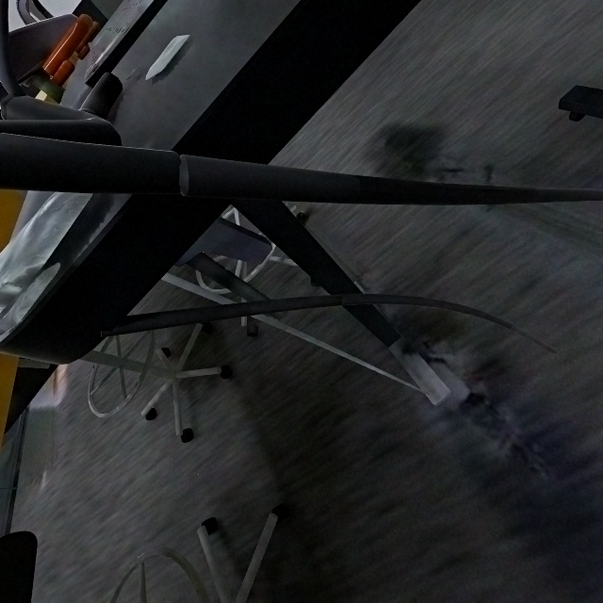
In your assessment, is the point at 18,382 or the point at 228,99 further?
the point at 18,382

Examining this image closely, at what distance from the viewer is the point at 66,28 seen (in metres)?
0.160

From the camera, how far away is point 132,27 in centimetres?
14.7

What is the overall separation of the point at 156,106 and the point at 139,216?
3.3 centimetres

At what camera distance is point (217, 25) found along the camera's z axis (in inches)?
2.75

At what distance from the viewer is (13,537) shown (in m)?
0.470

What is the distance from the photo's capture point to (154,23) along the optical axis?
137mm

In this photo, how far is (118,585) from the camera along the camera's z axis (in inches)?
31.64

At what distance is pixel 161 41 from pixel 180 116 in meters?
0.079

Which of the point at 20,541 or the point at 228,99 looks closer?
the point at 228,99

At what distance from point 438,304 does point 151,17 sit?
20.6cm

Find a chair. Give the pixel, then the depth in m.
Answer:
(226, 369), 1.384 m

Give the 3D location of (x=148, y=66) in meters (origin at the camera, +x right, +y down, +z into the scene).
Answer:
(-0.052, -0.079, 0.099)

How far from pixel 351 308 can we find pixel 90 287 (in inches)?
26.75

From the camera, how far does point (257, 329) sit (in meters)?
1.415

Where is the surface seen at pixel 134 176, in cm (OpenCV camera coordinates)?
(-2.3, -1.7, 4.1)

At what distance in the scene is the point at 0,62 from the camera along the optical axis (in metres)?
0.135

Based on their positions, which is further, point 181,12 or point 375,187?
point 181,12
